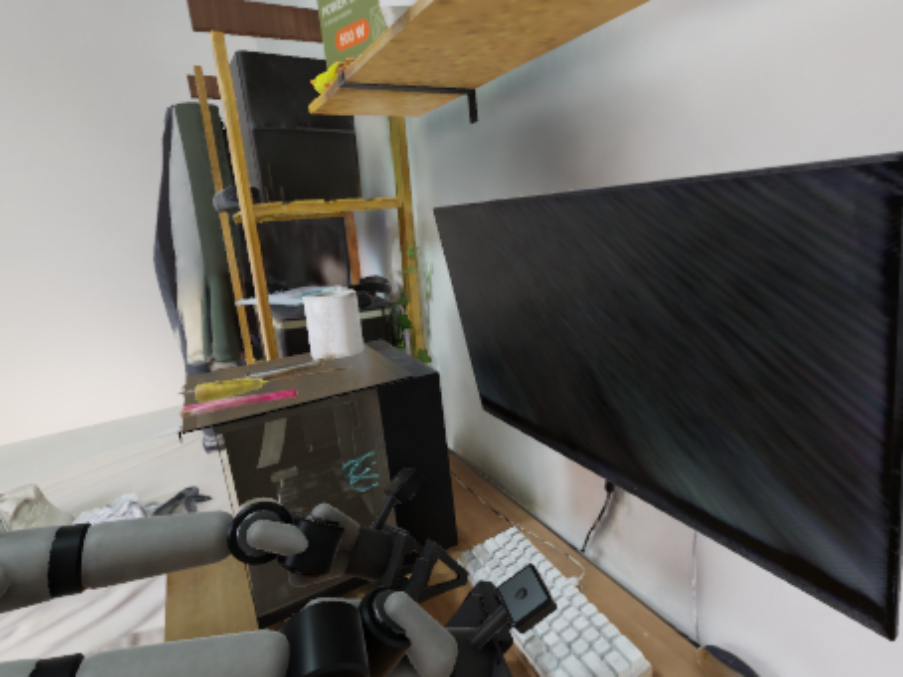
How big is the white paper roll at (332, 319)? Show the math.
Actual span ≈ 11.0 cm
Endpoints: (328, 290), (338, 358)
Span in pixels = √((338 - 328)² + (358 - 290)²) = 69 px
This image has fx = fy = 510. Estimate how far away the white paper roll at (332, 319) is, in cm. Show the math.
Distance from the camera = focal length × actual span / span in pixels = 510 × 11.0 / 69 = 81.3 cm
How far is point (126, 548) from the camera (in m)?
0.48
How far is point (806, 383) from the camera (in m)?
0.29
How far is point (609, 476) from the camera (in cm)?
50.1
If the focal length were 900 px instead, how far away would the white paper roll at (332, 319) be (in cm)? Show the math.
Distance from the camera = focal length × actual span / span in pixels = 900 × 11.0 / 69 = 143.5 cm
